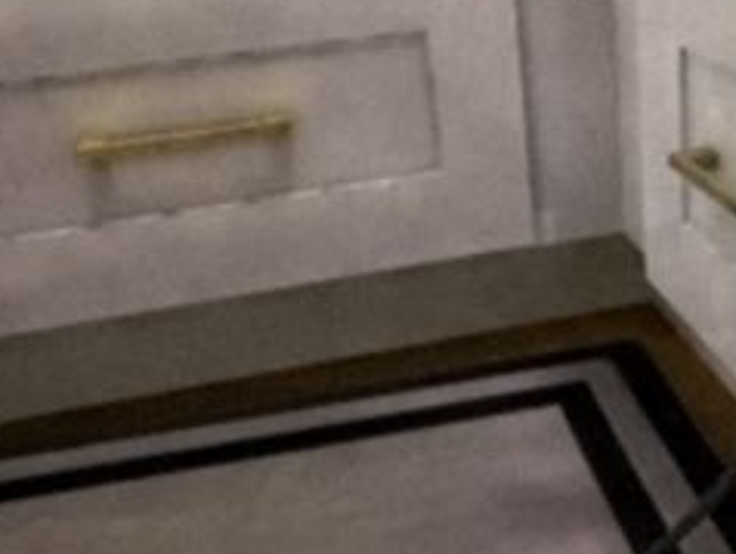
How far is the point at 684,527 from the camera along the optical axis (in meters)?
0.472

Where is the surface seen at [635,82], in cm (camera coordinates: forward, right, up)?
(71.5, 20.8, 15.2)

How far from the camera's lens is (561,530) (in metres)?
0.644

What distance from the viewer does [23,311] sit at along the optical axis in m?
0.786

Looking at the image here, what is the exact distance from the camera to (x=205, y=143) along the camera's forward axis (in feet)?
2.464

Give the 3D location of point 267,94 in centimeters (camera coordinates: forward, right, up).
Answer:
(74.0, -7.3, 13.9)

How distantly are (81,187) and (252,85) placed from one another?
0.148 meters

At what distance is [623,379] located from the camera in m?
0.804

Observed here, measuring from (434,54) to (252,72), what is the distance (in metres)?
0.138

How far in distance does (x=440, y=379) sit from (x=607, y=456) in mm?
192

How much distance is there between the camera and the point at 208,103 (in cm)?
73.9

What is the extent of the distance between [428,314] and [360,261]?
15.9cm

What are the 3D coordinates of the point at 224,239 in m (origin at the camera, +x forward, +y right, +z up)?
(0.778, -0.110, 0.030)

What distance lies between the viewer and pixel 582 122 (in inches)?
30.42

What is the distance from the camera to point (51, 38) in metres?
0.708

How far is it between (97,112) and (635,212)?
0.424 meters

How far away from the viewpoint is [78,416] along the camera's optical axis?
0.922 meters
